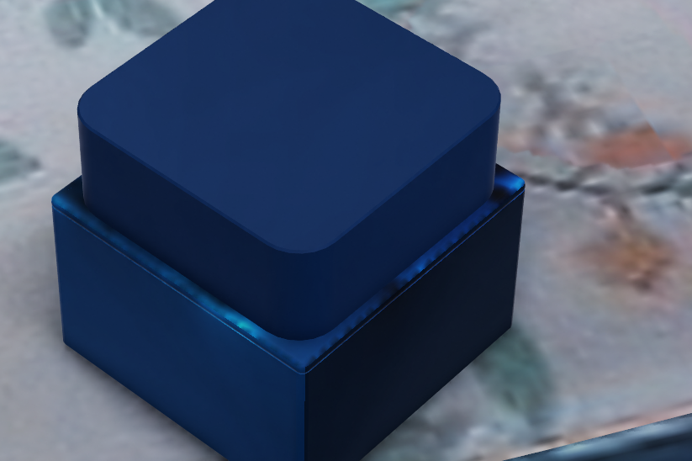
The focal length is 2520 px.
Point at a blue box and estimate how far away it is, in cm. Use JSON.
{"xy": [337, 259], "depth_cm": 42.4}
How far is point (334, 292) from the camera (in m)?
0.429
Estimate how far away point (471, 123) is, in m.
0.441
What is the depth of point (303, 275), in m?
0.422
